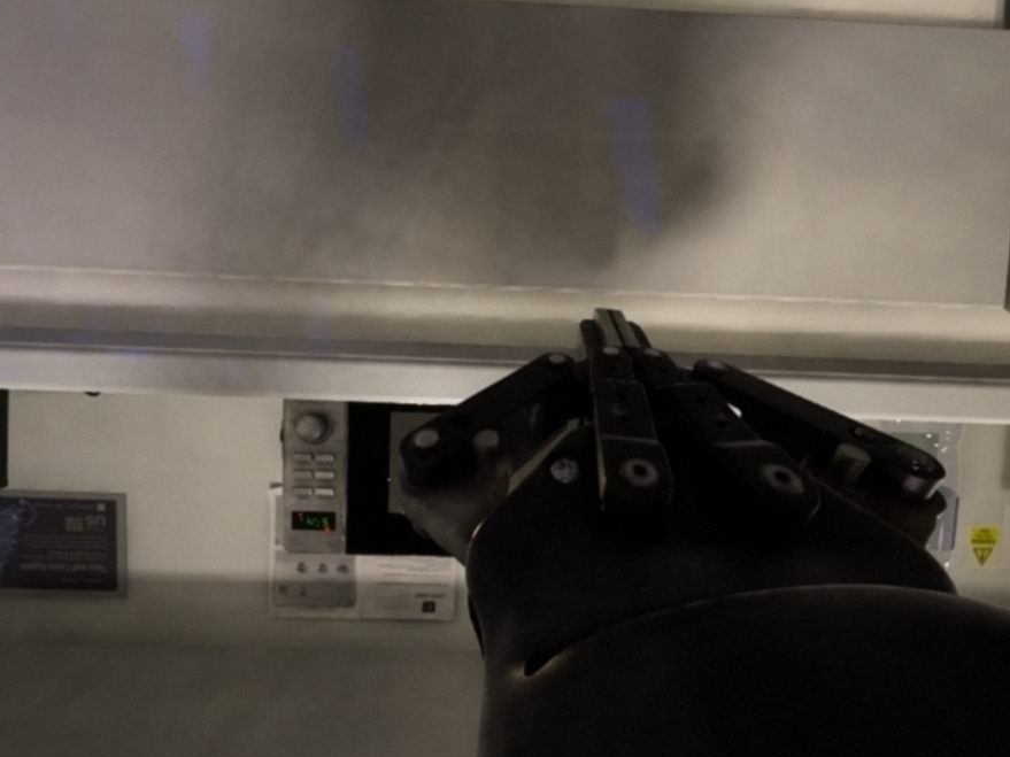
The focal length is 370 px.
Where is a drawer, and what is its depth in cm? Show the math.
Location: (835, 134)
Edges: (479, 288), (491, 0)
Span in pixels = √((491 − 479)² + (288 − 0)²) = 288 px
Actual span ≈ 15.3 cm
Depth = focal length × actual span / span in pixels = 370 × 15.3 / 288 = 19.7 cm
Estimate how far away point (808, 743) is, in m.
0.025
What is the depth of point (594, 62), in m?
0.198
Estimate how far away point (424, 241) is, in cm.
20.1
